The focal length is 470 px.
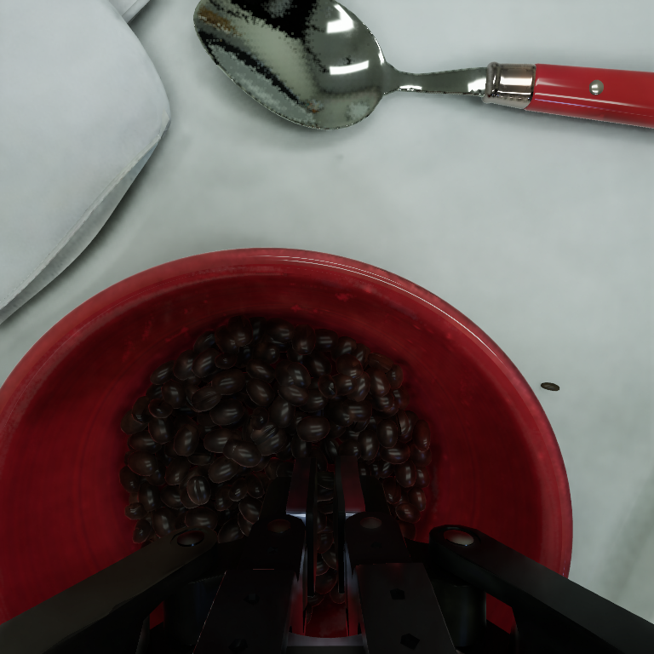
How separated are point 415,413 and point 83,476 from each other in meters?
0.11

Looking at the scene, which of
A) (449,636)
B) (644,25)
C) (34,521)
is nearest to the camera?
(449,636)

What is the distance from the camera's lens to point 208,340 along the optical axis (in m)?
0.15

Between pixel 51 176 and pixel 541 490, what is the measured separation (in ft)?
0.56

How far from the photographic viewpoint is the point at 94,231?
0.517 ft

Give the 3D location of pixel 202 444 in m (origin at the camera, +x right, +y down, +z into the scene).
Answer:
(-0.042, 0.040, 0.161)

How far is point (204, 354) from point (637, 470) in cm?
16.8

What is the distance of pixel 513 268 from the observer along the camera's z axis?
0.558 ft

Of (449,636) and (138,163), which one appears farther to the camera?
(138,163)

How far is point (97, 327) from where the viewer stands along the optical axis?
0.380ft

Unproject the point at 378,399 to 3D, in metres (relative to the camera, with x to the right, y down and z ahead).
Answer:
(0.017, 0.025, 0.161)

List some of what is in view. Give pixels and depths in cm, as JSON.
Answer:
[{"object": "red handled spoon", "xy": [335, 50], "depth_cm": 15.6}]

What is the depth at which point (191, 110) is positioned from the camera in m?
0.16

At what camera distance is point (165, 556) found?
0.307 feet

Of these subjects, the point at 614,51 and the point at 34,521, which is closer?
the point at 34,521

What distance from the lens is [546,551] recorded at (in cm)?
13.0

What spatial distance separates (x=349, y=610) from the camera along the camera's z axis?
0.09 metres

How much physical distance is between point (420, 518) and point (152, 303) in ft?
0.40
